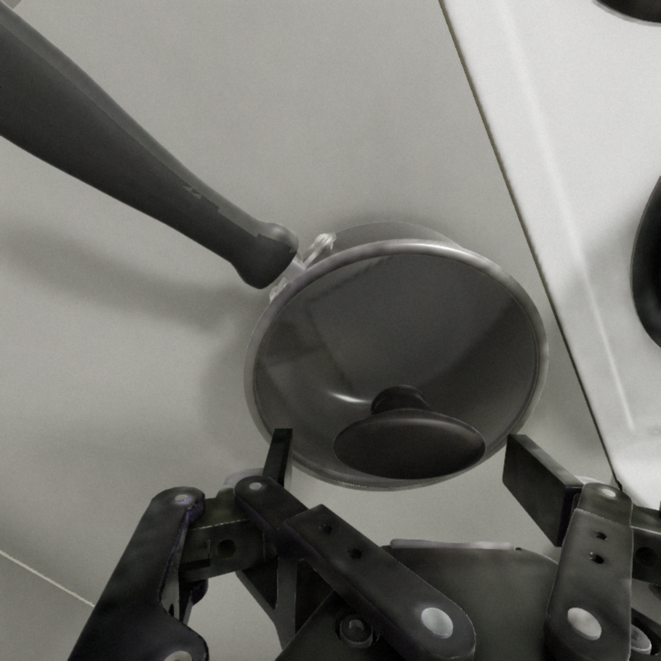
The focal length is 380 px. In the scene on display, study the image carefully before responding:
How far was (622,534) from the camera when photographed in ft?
0.28

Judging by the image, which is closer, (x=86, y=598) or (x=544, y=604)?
(x=544, y=604)

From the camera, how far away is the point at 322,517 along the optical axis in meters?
0.09

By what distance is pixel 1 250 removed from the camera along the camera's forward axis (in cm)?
23.7

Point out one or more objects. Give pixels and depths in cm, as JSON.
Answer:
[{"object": "glass lid", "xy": [373, 351], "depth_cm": 17.1}]

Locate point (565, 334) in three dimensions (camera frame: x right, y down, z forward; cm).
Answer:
(16.8, 0.3, 27.1)

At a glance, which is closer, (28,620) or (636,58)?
(636,58)

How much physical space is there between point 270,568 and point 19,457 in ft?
1.09

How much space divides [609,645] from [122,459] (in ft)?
1.15

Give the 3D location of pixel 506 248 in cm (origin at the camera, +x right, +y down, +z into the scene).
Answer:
(11.2, -5.2, 24.1)

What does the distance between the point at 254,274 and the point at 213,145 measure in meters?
0.10

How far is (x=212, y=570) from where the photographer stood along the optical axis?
0.10 m

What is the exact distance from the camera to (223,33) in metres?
0.19

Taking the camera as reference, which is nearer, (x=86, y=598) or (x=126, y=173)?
(x=126, y=173)

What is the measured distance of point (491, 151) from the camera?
0.702 ft

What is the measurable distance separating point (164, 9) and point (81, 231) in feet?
0.42

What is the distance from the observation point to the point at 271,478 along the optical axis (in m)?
0.11

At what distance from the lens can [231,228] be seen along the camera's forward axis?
0.489 feet
